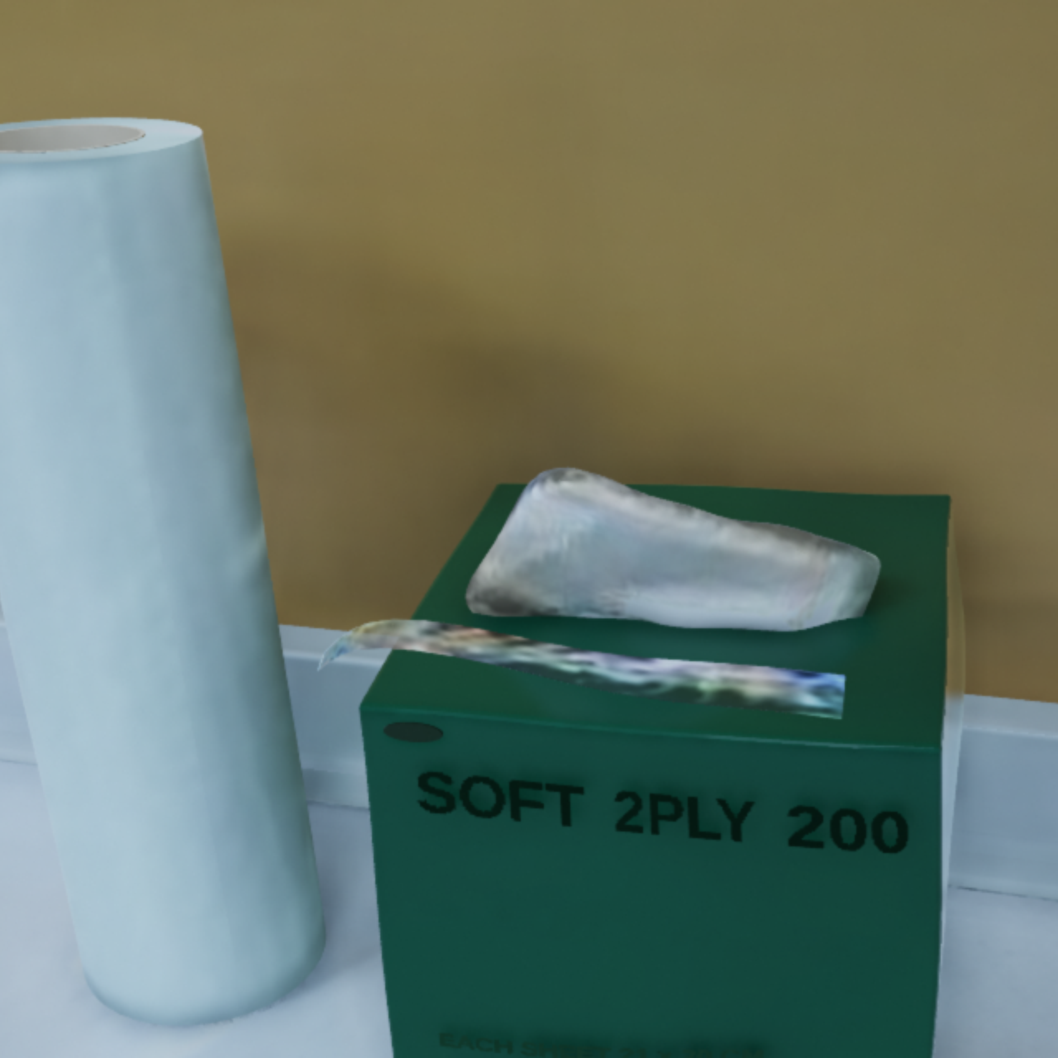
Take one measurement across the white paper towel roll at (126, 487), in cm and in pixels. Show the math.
Real size: about 22.0 cm
Endpoints: (47, 120), (241, 1014)
Size in pixels = sqrt((241 - 47)^2 + (1014 - 120)^2) = 915 px
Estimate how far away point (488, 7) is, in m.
0.460
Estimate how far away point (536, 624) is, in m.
0.391
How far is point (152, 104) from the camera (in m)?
0.499
